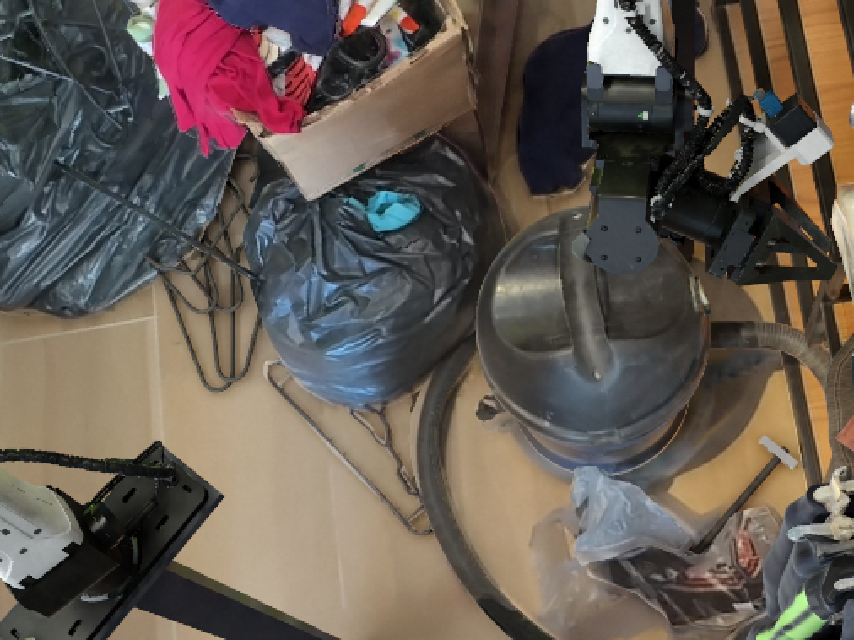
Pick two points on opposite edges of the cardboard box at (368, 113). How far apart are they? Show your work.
Actual size ≈ 30.6 cm
Endpoints: (283, 172), (472, 43)
Apparent size = √((472 - 283)² + (172 - 43)²) = 229 px
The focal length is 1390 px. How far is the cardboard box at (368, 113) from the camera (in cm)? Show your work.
Depth = focal length × actual size / apparent size = 1390 × 30.6 / 229 = 185.7 cm
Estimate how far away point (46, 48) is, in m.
2.086
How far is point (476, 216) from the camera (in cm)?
206.6
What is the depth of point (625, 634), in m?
2.048
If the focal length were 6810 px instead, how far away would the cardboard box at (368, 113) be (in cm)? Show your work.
Depth = focal length × actual size / apparent size = 6810 × 30.6 / 229 = 910.0 cm
